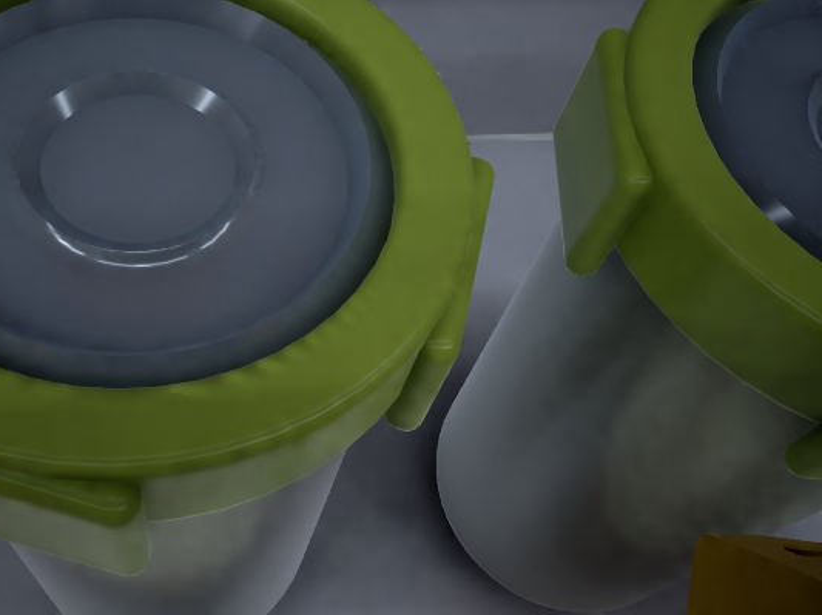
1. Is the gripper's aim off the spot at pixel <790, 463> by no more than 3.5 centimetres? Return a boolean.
False
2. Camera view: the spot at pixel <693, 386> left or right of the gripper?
Right
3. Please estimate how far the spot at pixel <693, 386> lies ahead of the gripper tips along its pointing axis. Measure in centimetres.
2.2 centimetres
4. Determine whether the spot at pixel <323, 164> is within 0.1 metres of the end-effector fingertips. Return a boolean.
True
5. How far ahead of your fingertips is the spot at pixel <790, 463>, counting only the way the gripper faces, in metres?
0.010 metres
